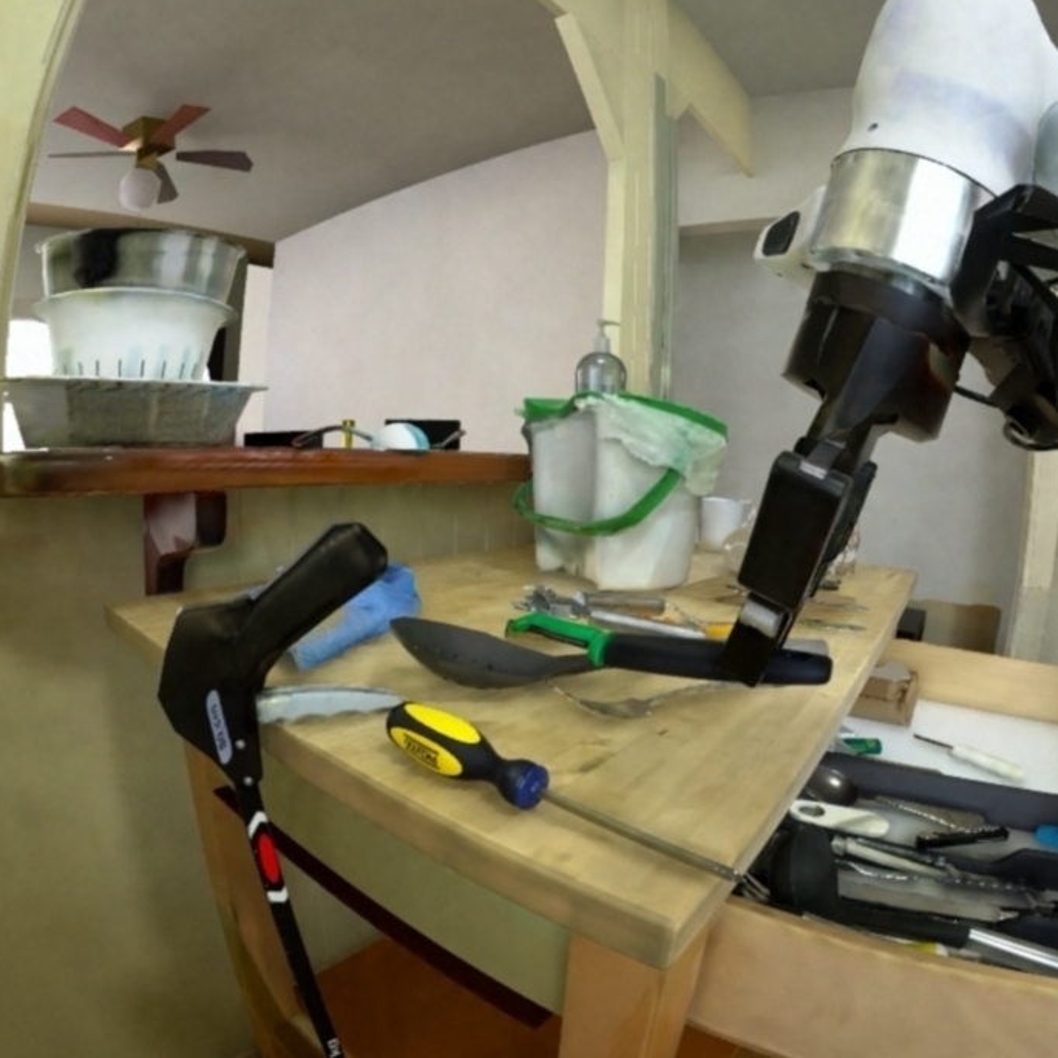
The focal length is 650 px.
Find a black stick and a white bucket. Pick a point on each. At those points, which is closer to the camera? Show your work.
Black stick: at (209, 641), depth ≈ 32.1 cm
White bucket: at (643, 484), depth ≈ 73.9 cm
Compare the depths: 32.1 < 73.9
Closer to the camera: black stick
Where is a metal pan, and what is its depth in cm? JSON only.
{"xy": [169, 423], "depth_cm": 51.3}
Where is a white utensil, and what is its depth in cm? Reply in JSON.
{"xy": [845, 819], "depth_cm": 54.9}
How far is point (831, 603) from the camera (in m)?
0.708
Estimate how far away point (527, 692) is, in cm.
43.0
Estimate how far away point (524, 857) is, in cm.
24.1
